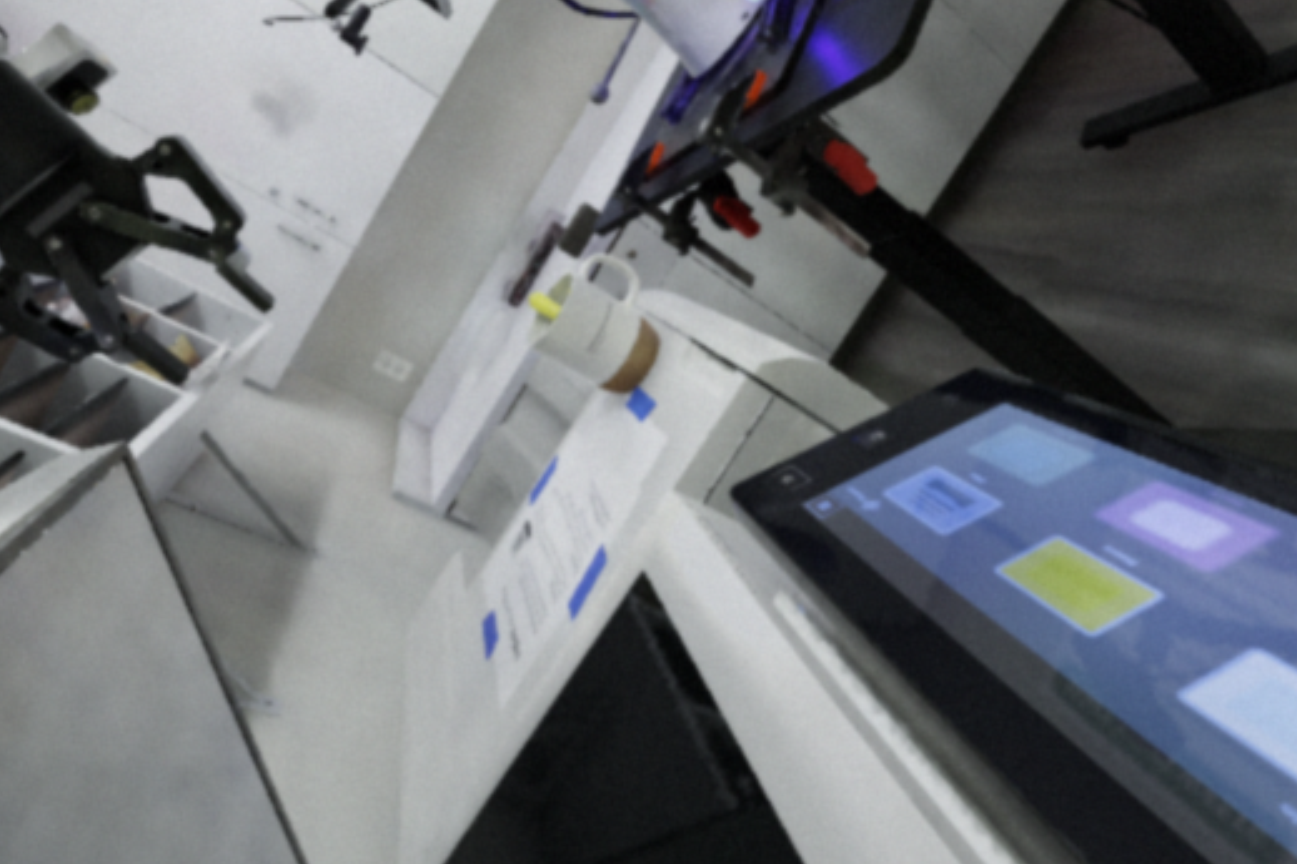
Operator: how far the white paper @ x=617, y=442 from the white mug @ x=594, y=341
(in centimeters) No need to be exact.
Robot: 10 centimeters
Operator: In the real world, how wide is the white mug? (in centimeters) No need to be exact.
Robot: 13 centimeters
